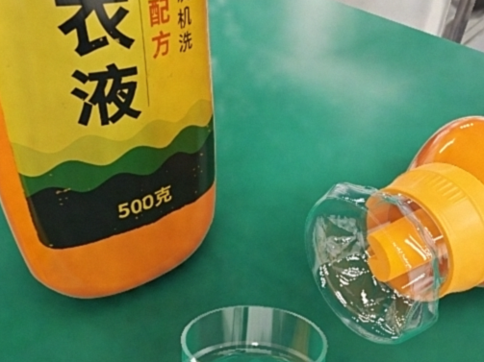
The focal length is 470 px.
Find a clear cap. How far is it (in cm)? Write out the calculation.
Position in the image: (348, 242)
Endpoints: (305, 248), (446, 282)
Apparent size = √((446 - 305)² + (282 - 248)²) = 145 px
Actual size ≈ 5.8 cm
Depth = focal length · actual size / apparent size = 470 · 5.8 / 145 = 18.8 cm
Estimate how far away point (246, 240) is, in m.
0.240
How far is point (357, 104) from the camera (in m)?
0.372
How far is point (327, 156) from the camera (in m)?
0.308
